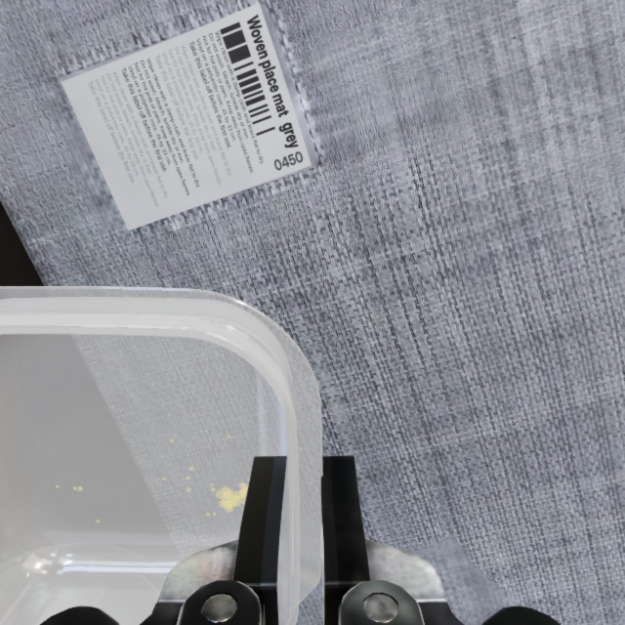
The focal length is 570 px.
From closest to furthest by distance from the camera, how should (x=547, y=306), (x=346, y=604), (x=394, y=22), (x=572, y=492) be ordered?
(x=346, y=604) → (x=394, y=22) → (x=547, y=306) → (x=572, y=492)

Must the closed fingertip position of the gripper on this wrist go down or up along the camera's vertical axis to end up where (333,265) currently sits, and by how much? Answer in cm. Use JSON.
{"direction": "up", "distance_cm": 5.6}

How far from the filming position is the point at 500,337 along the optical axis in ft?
0.594

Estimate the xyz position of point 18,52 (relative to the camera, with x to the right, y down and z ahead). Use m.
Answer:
(-0.084, -0.074, 0.162)

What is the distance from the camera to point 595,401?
0.186m

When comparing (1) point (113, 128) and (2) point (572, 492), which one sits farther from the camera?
(2) point (572, 492)

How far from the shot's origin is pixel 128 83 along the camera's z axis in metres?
0.163

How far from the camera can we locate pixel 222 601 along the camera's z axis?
0.083 meters

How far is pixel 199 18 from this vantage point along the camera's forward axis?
0.515ft

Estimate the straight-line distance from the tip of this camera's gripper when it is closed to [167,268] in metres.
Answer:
0.089

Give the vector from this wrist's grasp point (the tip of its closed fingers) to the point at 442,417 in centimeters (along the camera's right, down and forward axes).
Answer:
(4.6, -0.6, 6.3)

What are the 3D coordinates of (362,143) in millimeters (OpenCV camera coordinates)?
(15, -49, 165)

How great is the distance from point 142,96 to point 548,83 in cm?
11.5

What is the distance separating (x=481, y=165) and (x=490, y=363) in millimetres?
63

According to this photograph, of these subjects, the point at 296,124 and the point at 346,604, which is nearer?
the point at 346,604

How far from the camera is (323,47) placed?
0.157 m

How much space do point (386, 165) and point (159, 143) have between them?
67 mm

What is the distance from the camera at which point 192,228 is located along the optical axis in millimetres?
176

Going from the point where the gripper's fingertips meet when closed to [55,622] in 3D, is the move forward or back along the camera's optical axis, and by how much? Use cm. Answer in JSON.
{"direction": "back", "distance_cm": 4.8}

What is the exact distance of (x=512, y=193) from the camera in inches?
6.56

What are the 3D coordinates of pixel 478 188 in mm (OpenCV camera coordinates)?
(49, -36, 167)

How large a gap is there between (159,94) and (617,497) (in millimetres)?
200

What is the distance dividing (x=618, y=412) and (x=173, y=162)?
163 millimetres

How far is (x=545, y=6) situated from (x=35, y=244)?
16.4 cm

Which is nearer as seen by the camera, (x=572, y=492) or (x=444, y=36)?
(x=444, y=36)

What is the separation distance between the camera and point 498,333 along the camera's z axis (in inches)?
7.11

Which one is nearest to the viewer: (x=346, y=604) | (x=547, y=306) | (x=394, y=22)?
(x=346, y=604)
